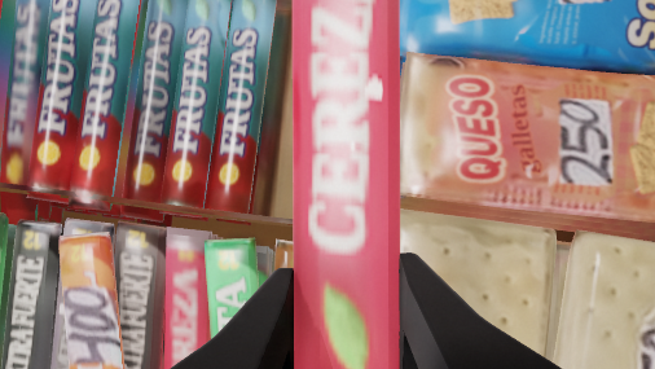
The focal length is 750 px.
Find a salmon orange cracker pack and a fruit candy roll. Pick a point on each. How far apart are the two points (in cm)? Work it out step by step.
Salmon orange cracker pack: pixel (541, 159), depth: about 27.1 cm
Fruit candy roll: pixel (153, 132), depth: about 29.6 cm
Gap in the image plane: about 14.8 cm
Depth gap = 29.6 - 27.1 = 2.5 cm
Total distance = sqrt(gap in the image plane^2 + depth gap^2) = sqrt(14.8^2 + 2.5^2) = 15.0 cm
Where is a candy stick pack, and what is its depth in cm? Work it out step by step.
Location: (351, 255)
Edge pixels: (292, 233), (399, 232)
Size in the image = sqrt((399 - 292)^2 + (233 - 232)^2) = 107 px
Physical size: about 1.8 cm
Distance = focal length * physical size / size in the image = 750 * 1.8 / 107 = 12.6 cm
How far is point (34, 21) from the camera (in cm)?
29.1
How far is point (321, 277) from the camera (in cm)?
12.3
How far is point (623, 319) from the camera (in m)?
0.262
